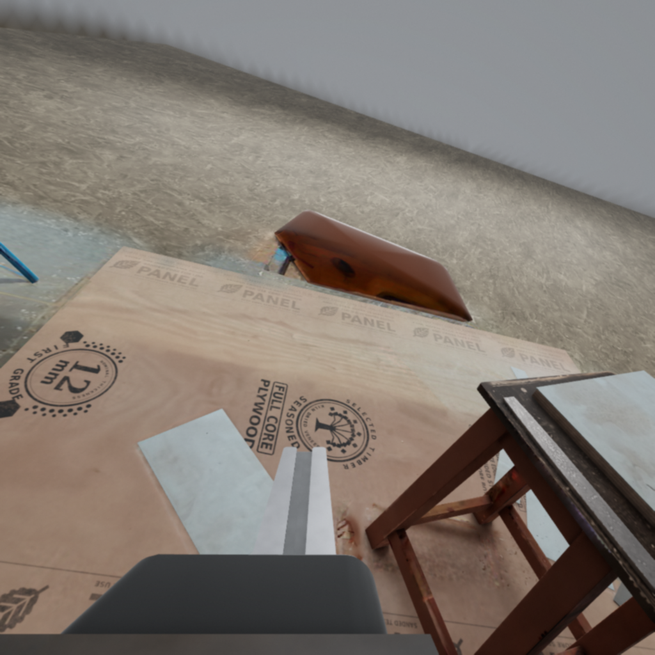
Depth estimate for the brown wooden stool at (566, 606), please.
17.6 inches
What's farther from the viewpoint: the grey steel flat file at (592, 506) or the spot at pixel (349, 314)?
The spot at pixel (349, 314)
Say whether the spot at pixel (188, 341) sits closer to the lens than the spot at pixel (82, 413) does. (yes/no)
No
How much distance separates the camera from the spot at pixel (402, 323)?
58.7 inches
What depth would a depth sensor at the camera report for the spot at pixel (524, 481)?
30.5 inches
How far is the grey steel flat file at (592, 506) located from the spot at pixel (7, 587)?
33.2 inches
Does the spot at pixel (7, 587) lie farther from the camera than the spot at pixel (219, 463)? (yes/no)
No
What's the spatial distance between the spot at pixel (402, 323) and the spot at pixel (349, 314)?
8.3 inches
